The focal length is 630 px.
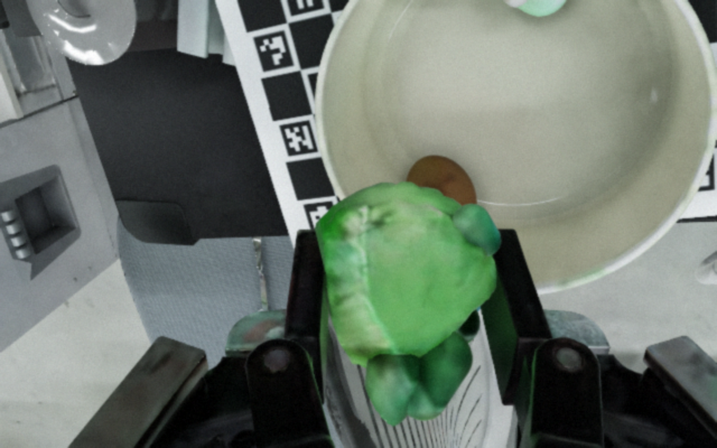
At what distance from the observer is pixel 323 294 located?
0.450 ft

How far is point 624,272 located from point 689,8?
3.557 feet

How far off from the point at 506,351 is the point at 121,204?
332 millimetres

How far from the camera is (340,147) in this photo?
0.234m

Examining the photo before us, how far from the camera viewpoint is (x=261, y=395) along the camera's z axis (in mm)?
111

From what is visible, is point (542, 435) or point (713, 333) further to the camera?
point (713, 333)

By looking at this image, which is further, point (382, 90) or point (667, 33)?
point (382, 90)

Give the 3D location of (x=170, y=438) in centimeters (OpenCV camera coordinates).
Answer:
(-3.2, 3.6, 10.7)

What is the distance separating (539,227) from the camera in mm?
263

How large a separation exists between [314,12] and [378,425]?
9.23 inches

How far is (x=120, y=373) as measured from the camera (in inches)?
66.75

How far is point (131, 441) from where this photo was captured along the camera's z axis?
0.099 metres

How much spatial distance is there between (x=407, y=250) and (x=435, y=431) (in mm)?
412

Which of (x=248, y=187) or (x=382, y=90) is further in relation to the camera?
(x=248, y=187)

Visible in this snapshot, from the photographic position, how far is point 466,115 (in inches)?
10.33

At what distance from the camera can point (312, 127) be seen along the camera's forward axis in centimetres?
28.6

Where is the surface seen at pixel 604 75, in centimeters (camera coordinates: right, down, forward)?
(9.4, -5.7, 24.1)
